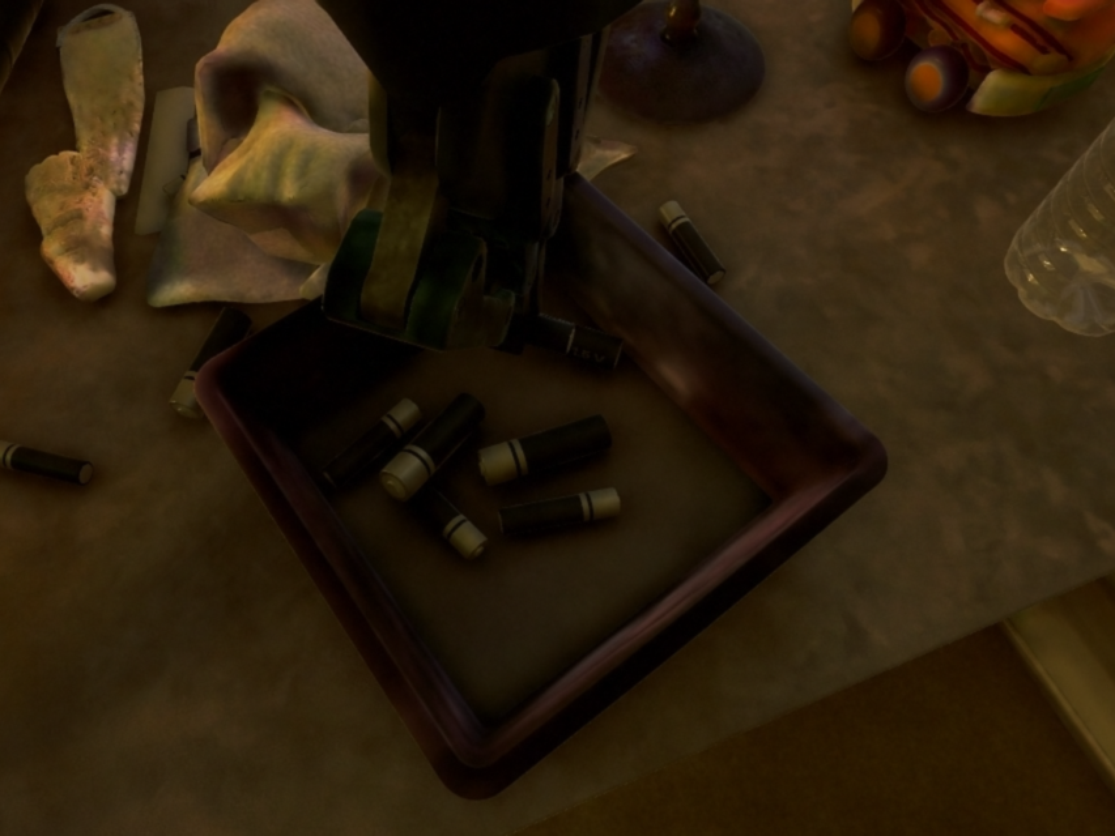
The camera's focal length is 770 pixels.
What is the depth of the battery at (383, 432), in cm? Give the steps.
Actual span ~ 4.5 cm
Edges: (328, 480), (416, 405)
Span in the image = sqrt((416 - 328)**2 + (480 - 405)**2) = 116 px
Distance = focal length * actual span / span in the image = 770 * 4.5 / 116 = 29.9 cm
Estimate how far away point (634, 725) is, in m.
0.257
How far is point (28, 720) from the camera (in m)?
0.267
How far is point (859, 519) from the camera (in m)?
0.287
